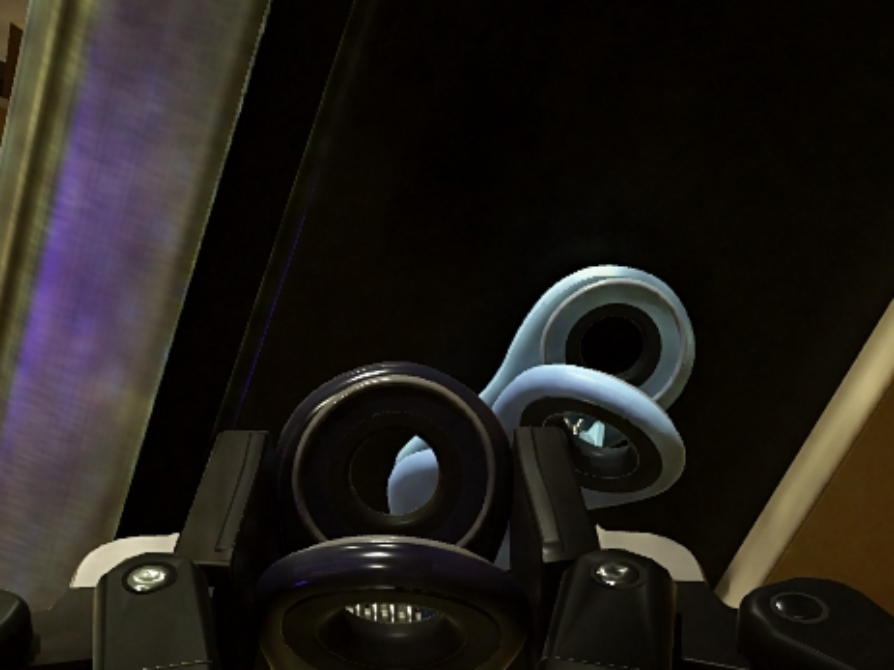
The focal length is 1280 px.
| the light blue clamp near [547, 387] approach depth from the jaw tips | 36 millimeters |
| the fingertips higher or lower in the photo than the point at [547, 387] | lower |
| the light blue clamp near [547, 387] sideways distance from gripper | right: 25 millimeters |
